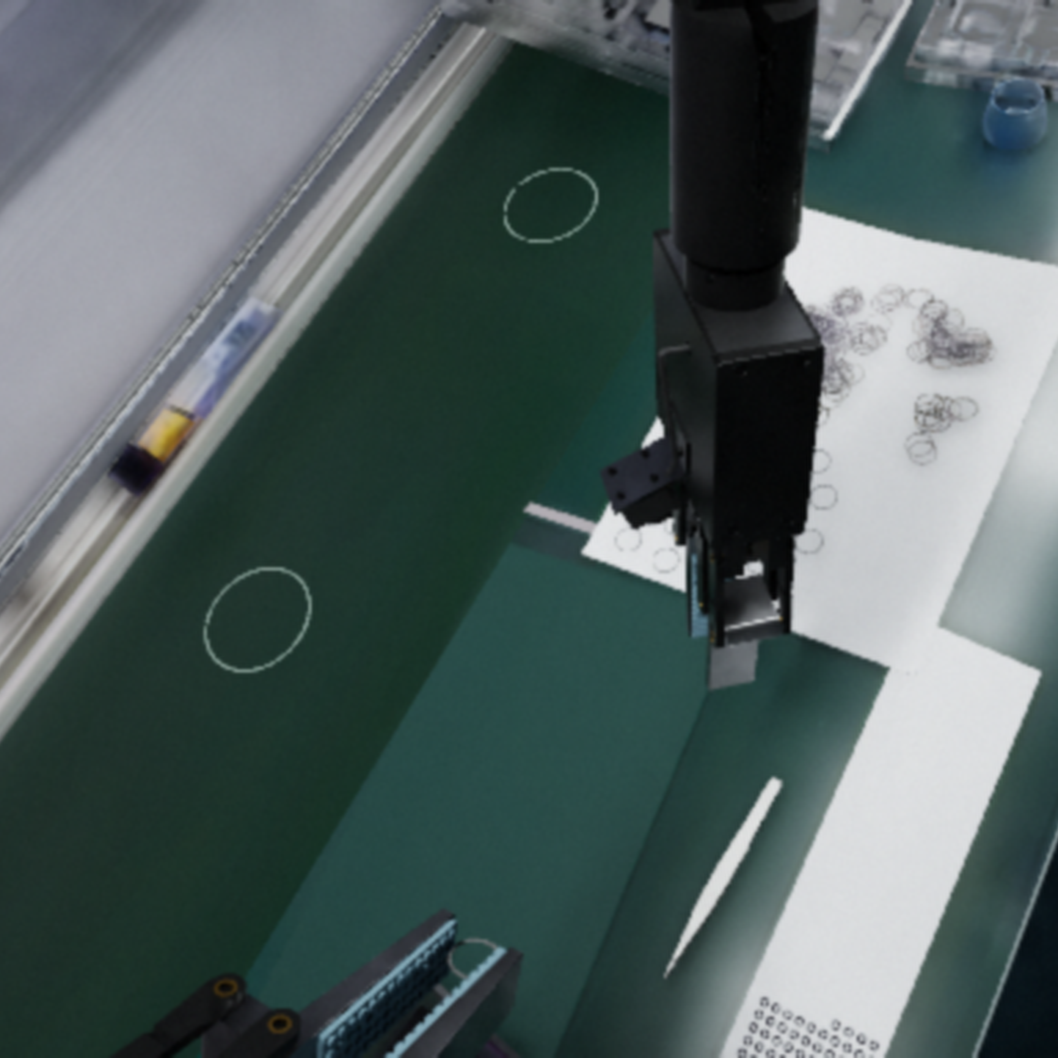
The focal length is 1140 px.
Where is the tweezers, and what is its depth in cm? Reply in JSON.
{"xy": [737, 852], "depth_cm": 62.3}
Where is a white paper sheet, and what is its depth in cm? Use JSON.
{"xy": [883, 546], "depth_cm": 69.5}
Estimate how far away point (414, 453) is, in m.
0.802
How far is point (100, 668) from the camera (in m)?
0.770
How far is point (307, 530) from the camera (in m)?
0.790
